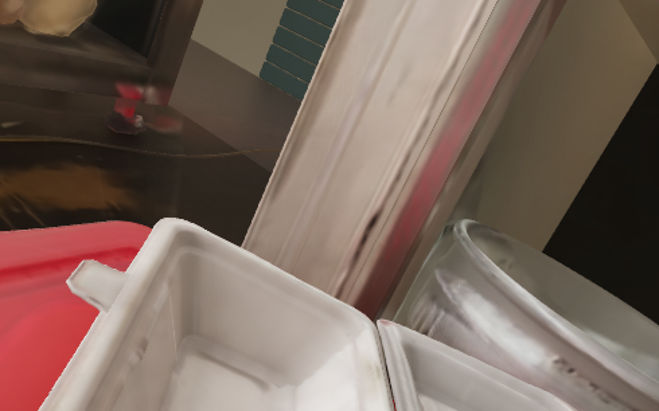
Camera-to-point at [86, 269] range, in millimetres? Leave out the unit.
215

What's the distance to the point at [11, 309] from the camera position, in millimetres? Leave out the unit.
258

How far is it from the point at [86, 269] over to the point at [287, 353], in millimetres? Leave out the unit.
111

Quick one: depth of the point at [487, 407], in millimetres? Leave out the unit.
322

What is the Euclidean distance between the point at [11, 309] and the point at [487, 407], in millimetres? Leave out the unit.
235

